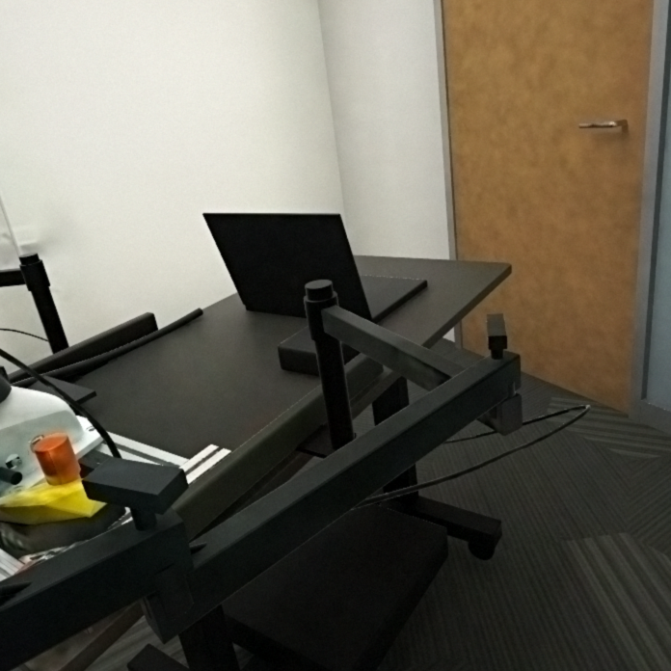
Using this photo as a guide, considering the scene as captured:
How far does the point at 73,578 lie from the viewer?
9.66 inches

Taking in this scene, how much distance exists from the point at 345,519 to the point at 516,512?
58.1cm

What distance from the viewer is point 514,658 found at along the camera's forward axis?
4.398ft

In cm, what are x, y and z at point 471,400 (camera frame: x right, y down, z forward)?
(9.4, 4.5, 40.6)

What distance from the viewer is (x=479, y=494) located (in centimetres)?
187.4

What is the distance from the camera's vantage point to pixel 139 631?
1565 millimetres

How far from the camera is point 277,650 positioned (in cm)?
122.7

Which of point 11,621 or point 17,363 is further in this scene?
point 17,363

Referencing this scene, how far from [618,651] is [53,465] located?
1301 mm

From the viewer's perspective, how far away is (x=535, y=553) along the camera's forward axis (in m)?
1.615

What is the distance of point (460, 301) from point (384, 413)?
0.484m

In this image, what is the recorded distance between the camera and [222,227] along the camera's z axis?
46.96 inches

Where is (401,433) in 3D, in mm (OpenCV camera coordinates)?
(41, 60, 364)

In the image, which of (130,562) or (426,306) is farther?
(426,306)

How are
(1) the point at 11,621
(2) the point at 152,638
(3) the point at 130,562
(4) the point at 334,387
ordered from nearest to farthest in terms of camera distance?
(1) the point at 11,621, (3) the point at 130,562, (4) the point at 334,387, (2) the point at 152,638

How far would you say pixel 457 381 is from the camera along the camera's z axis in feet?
1.350

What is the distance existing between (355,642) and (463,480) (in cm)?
86.4
